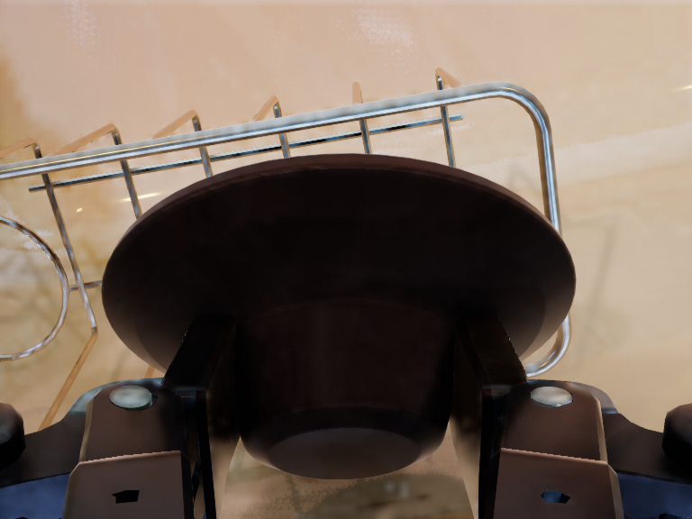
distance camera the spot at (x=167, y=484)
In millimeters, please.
~76 millimetres.
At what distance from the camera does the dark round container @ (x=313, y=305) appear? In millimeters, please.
~130 millimetres.
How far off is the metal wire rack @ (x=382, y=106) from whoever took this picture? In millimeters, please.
~173 millimetres.
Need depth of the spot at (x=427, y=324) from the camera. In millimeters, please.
~134 millimetres.
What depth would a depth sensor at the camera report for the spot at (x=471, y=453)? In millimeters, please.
~121 millimetres.
